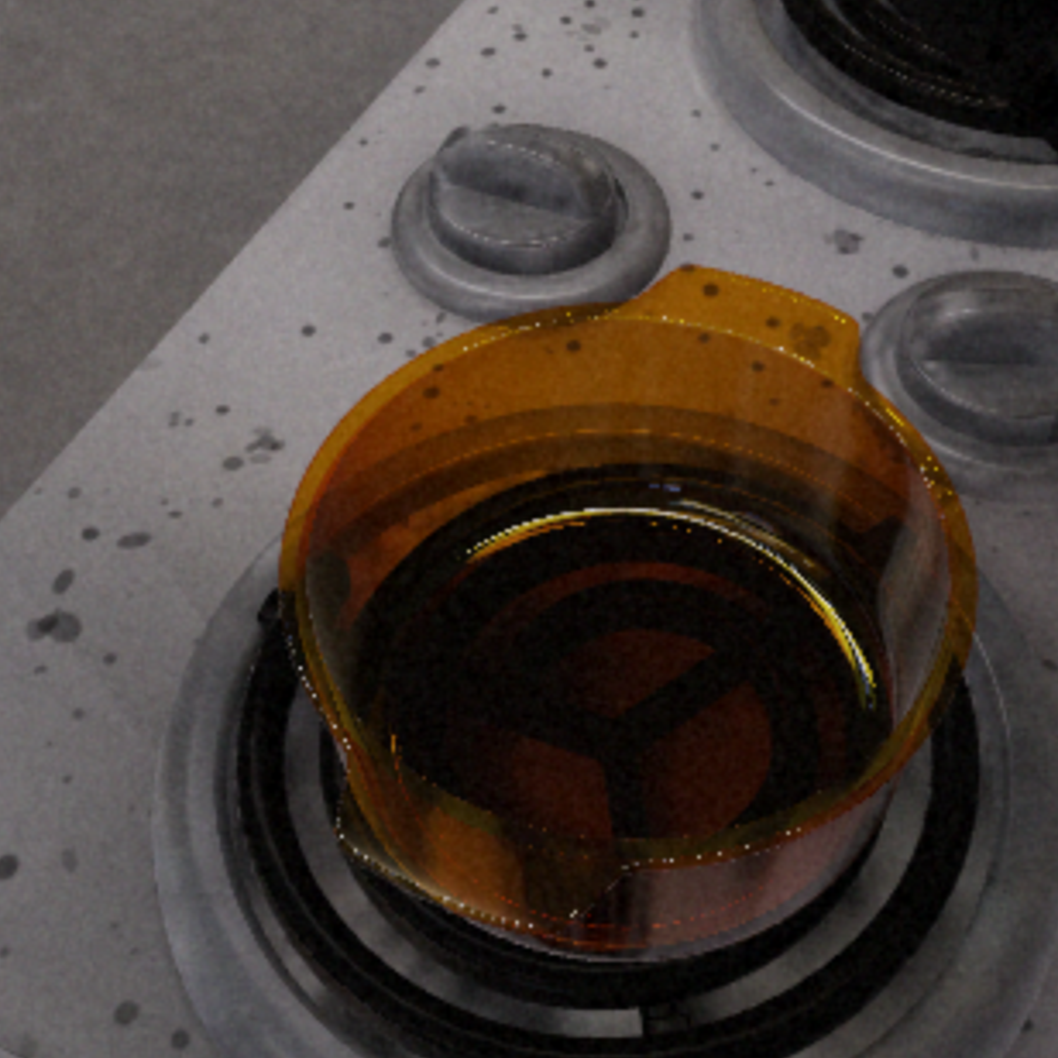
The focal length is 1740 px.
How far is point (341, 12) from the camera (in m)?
1.390
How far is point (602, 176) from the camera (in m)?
0.324
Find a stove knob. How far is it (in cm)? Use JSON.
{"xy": [1011, 372], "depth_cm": 30.0}
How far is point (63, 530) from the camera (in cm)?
28.9
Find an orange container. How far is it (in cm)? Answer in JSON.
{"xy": [589, 681], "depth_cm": 24.6}
